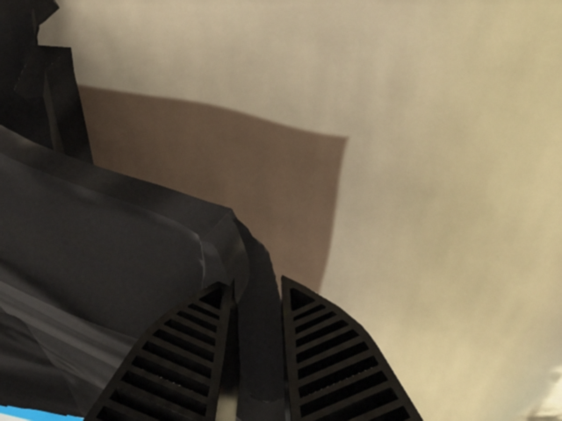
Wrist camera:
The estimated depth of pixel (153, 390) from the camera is 10.8 cm.
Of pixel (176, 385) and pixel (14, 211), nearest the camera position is pixel (176, 385).
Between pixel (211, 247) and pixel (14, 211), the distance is 4.9 cm.
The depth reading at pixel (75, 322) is 15.6 cm.
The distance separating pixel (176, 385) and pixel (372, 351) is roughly 3.3 cm.
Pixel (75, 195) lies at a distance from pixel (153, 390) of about 4.2 cm.
